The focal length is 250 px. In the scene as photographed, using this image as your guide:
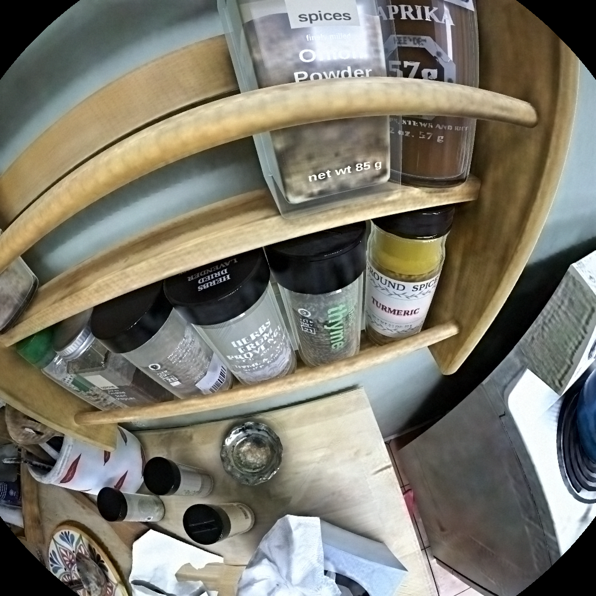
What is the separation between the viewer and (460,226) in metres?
0.113

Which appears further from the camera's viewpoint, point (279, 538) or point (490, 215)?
point (279, 538)

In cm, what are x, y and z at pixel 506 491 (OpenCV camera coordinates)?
(38.3, 35.6, 25.4)

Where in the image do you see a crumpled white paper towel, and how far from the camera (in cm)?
(154, 543), 20.8 cm

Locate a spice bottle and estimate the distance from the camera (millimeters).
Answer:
(244, 522), 221 millimeters

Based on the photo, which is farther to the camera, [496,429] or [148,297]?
[496,429]

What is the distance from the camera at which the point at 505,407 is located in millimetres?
284

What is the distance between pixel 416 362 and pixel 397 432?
2.817 feet

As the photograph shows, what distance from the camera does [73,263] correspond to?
0.132 meters

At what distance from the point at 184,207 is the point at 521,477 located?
1.847 feet

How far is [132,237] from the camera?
99 mm

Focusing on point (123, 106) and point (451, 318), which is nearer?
point (123, 106)

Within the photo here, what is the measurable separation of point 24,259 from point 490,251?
0.995 ft

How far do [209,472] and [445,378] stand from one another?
0.551 m

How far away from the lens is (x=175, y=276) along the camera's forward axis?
0.371 ft

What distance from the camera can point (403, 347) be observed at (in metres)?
0.136

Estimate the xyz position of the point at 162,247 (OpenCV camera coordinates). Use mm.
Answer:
(-51, -19, 85)

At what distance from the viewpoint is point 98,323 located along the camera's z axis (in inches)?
4.03

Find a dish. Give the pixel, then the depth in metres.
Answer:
(246, 442), 0.329 metres

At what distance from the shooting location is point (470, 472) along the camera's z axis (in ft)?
1.270
